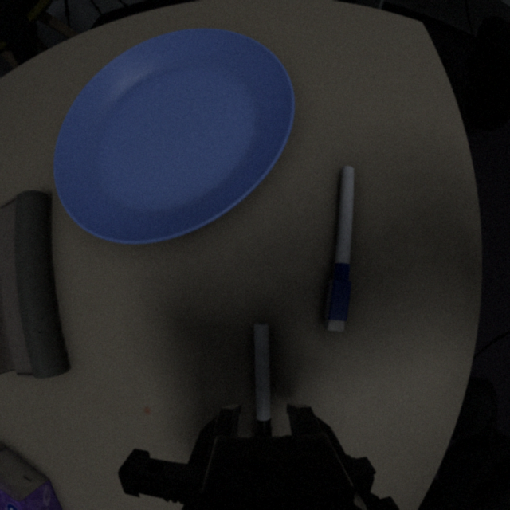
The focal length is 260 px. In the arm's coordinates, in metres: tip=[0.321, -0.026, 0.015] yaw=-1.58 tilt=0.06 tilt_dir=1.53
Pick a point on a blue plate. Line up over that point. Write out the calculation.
Blue plate: at (131, 131)
Going straight down, the gripper lands at: (263, 405)
Error right in the image ≈ -0.105 m
Error up in the image ≈ 0.194 m
Image right, in the arm's axes = (cos(yaw), sin(yaw)) = (cos(-1.58), sin(-1.58)) = (-0.009, -1.000)
Image up, in the arm's axes = (-sin(yaw), cos(yaw)) = (1.000, -0.009)
Move = error right × image right + error up × image up = -0.105 × (-0.009, -1.000) + 0.194 × (1.000, -0.009) = (0.195, 0.103) m
Goal = tip + move = (0.321, -0.026) + (0.195, 0.103) = (0.516, 0.077) m
Distance to move = √(0.195² + 0.103²) = 0.221 m
Lined up to begin with (within 0.02 m)? 0.221 ≥ 0.02, so no
